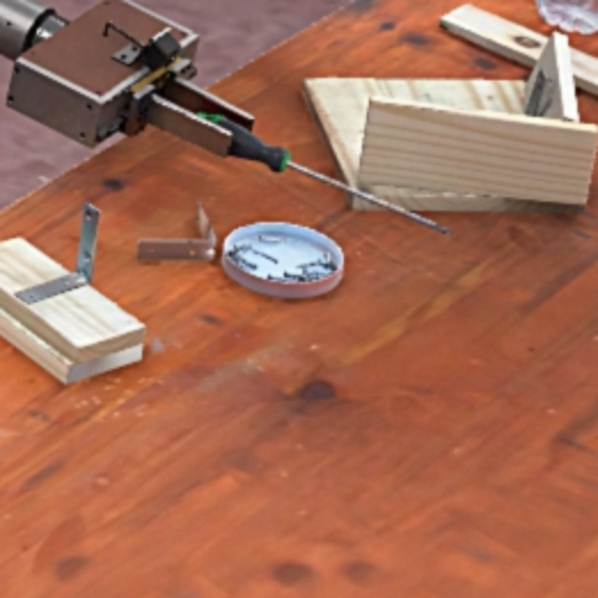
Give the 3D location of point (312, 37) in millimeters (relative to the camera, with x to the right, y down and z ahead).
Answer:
(12, -229, 3505)

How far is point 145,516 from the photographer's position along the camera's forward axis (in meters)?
2.81

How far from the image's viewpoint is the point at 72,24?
3177 mm

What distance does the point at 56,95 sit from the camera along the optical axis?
310.8 cm

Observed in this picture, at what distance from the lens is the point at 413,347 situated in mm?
3064

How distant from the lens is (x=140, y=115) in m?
3.13

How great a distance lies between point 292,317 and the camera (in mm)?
3080

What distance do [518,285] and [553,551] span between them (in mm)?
379

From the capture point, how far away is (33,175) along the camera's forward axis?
16.262ft

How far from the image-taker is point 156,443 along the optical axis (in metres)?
2.90

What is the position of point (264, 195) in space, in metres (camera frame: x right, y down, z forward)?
(-0.028, -0.084, 3.244)

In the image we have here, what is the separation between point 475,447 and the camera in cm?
294.8

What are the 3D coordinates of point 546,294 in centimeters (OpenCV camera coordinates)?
(19.6, -0.3, 316.1)

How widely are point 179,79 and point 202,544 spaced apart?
51.0cm

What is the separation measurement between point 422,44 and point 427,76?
2.43 inches
